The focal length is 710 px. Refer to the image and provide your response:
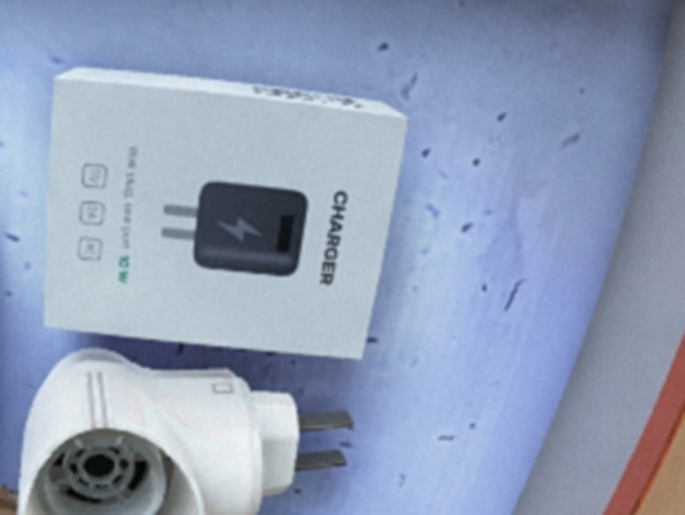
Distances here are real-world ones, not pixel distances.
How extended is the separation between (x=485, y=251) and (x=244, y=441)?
0.080 metres

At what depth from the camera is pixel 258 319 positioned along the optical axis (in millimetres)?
155

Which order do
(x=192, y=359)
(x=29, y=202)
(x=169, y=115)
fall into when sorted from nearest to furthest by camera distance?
(x=169, y=115)
(x=29, y=202)
(x=192, y=359)

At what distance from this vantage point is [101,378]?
0.145 m

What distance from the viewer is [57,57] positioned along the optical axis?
15.1 centimetres

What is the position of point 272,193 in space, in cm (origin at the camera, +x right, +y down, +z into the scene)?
(-1.4, -1.3, 14.6)

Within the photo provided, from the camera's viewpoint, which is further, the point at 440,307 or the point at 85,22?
the point at 440,307

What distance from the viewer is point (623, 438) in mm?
176

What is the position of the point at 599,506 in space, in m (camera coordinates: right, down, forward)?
(0.072, 0.066, 0.179)

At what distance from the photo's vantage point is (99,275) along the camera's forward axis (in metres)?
0.145

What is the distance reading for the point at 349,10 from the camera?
160 mm

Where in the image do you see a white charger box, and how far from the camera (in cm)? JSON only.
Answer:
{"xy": [188, 207], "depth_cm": 14.4}

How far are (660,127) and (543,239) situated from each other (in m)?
0.044

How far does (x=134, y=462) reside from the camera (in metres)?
0.159

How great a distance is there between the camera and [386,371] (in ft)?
0.635

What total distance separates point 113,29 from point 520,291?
0.124m

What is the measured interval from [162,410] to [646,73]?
0.149 metres
